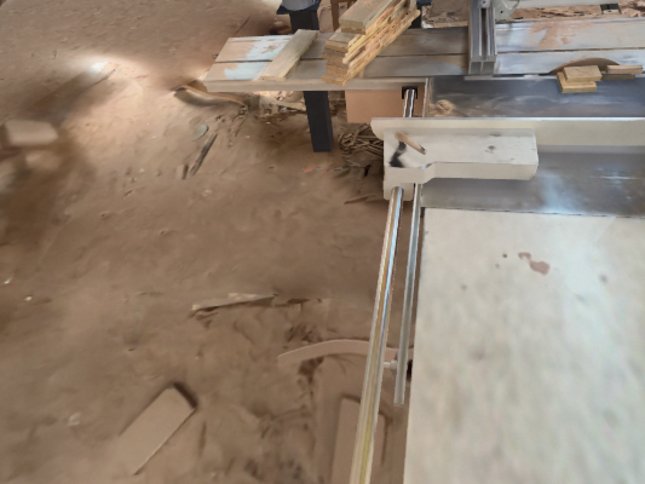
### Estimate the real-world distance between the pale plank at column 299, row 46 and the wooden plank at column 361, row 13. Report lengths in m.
0.37

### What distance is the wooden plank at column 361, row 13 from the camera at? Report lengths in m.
1.66

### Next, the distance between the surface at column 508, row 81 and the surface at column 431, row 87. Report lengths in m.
0.26

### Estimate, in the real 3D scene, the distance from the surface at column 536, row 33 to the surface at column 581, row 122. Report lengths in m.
0.65

